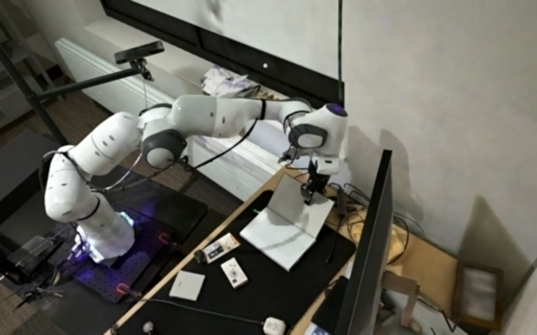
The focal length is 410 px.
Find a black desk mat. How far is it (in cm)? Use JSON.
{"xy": [262, 296], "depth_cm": 124.8}
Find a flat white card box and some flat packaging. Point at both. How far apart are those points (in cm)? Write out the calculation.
Flat white card box: pixel (183, 287), depth ≈ 129.1 cm
Flat packaging: pixel (230, 243), depth ≈ 138.6 cm
Offset across the image ≈ 18.5 cm
Depth offset = 138.6 − 129.1 = 9.5 cm
Total distance = √(offset across the image² + depth offset²) = √(18.5² + 9.5²) = 20.8 cm
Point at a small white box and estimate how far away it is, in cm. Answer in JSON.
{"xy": [238, 278], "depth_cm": 128.0}
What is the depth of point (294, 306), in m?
1.22
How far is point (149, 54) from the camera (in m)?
1.45
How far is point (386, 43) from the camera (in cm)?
110.3
